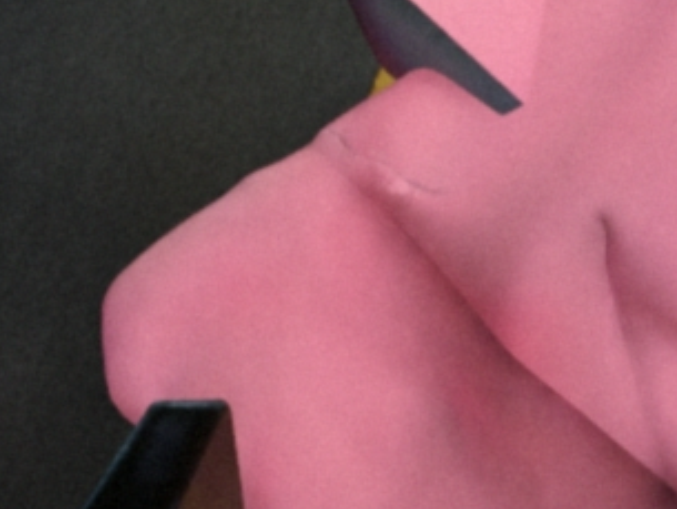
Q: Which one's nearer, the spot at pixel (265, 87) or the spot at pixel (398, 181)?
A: The spot at pixel (398, 181)
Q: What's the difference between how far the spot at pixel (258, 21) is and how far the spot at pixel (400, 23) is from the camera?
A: 98.4 centimetres
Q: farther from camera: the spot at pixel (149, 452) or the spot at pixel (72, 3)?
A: The spot at pixel (72, 3)
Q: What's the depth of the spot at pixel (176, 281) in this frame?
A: 21.9 centimetres
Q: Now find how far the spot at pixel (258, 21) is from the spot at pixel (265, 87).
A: 9.7 centimetres
